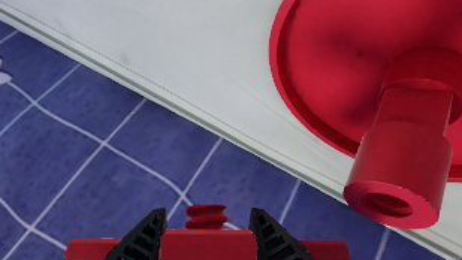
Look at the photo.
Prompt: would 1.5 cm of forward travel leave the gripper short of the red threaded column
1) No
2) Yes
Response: 2

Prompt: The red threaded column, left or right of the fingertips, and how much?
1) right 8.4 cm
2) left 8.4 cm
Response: 1

